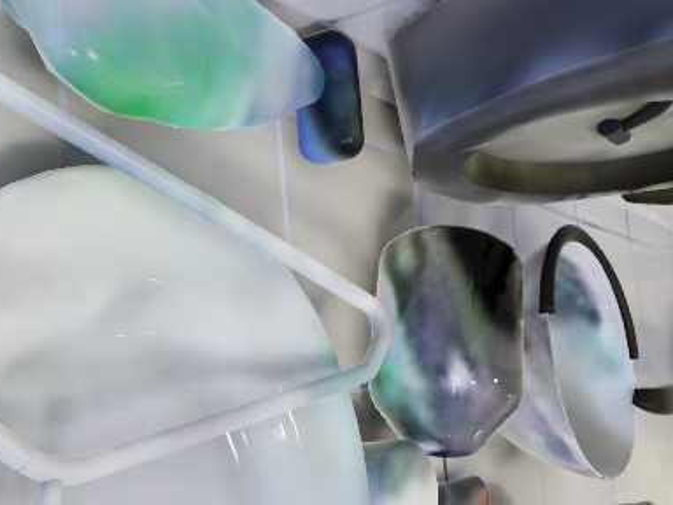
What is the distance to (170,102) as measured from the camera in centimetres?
31.5

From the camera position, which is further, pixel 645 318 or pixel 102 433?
pixel 645 318

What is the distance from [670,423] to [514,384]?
43.1 cm

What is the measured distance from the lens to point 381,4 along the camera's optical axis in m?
0.423

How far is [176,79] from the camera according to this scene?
0.312m

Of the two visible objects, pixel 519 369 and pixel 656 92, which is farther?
pixel 519 369

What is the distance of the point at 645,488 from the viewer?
28.02 inches

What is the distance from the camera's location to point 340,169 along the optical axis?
446mm

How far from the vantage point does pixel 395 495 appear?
0.374 metres

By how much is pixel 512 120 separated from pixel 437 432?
12.3cm

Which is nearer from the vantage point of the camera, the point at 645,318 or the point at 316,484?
the point at 316,484

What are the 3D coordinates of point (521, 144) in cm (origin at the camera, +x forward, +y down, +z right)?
(44.8, -4.7, 8.0)

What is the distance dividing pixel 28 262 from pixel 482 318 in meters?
0.196

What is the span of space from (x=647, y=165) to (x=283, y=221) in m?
0.186

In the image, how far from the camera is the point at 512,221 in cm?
59.6

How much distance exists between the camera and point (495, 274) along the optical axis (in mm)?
418

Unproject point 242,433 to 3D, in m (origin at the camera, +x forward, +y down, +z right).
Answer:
(0.348, 0.061, -0.031)
